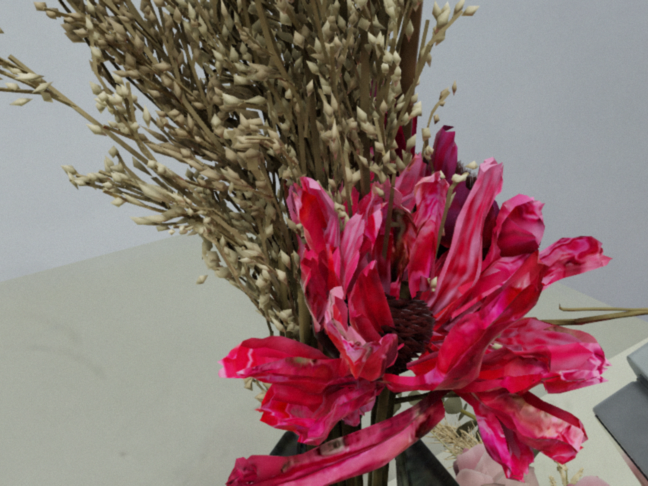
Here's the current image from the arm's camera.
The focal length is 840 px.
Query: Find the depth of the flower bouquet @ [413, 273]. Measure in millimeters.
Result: 118 mm
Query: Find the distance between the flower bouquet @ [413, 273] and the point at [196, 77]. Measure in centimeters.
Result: 4.0 cm
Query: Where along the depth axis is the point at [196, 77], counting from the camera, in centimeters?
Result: 11.1 cm
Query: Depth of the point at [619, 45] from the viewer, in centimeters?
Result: 118.3 cm
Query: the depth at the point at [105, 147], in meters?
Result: 0.754 m
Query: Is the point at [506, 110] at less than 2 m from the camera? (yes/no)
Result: yes
